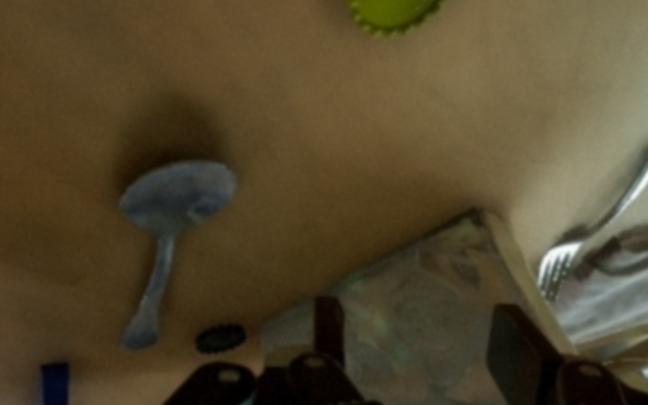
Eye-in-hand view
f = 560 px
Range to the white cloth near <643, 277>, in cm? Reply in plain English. Around 44.2 cm.
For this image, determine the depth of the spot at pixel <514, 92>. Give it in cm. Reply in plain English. Close to 24.0 cm.
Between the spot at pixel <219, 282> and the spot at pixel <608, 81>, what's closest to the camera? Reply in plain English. Pretty sure it's the spot at pixel <608, 81>.
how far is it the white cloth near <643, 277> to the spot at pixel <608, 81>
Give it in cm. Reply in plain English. Around 25.2 cm.
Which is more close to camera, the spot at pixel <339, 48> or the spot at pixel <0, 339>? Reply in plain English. The spot at pixel <339, 48> is the nearer one.
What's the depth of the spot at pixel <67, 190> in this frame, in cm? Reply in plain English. I'd say 20.5 cm.
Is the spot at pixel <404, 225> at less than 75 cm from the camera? yes
